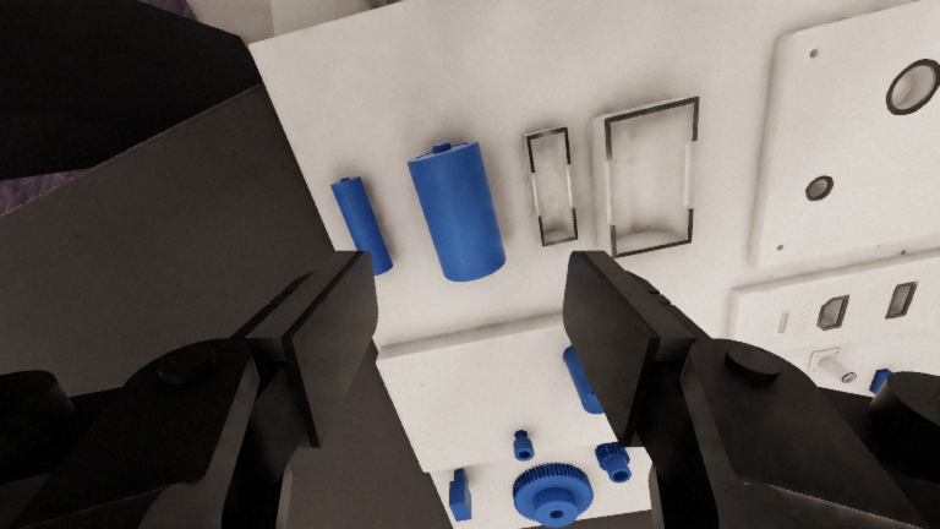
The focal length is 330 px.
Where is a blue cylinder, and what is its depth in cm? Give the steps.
Pixel: (366, 219)
Edge pixels: (344, 177), (383, 272)
Size in pixels = √((383 − 344)² + (272 − 177)²) = 103 px
Physical size ≈ 5.0 cm
Depth = focal length × physical size / size in pixels = 330 × 5.0 / 103 = 16.0 cm
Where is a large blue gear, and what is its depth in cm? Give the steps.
Pixel: (542, 486)
Edge pixels: (513, 494), (593, 494)
Size in pixels = 593 − 513 = 80 px
Physical size ≈ 6.3 cm
Depth = focal length × physical size / size in pixels = 330 × 6.3 / 80 = 26.0 cm
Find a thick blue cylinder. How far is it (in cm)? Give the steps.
Pixel: (438, 175)
Edge pixels: (440, 144), (483, 276)
Size in pixels = √((483 − 440)² + (276 − 144)²) = 139 px
Physical size ≈ 6.1 cm
Depth = focal length × physical size / size in pixels = 330 × 6.1 / 139 = 14.5 cm
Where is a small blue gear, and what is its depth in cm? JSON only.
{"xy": [619, 473], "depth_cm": 24.0}
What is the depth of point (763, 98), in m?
0.15
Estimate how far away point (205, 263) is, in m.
0.19
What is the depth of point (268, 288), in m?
0.20
